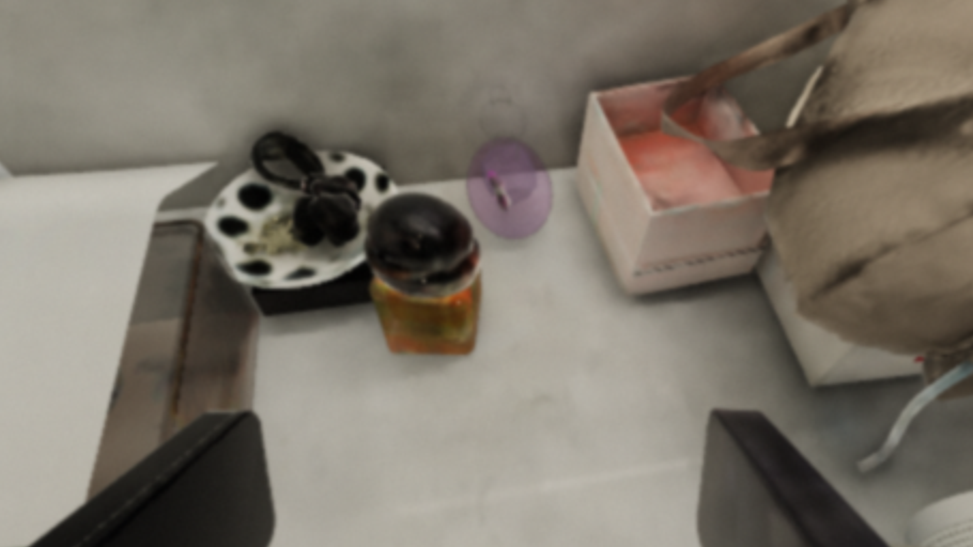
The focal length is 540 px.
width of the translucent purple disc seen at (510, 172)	4.3cm.
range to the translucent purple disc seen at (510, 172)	29.7cm.
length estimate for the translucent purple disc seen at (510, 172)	7.1cm.
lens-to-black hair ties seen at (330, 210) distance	26.1cm.
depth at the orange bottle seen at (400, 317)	25.3cm.
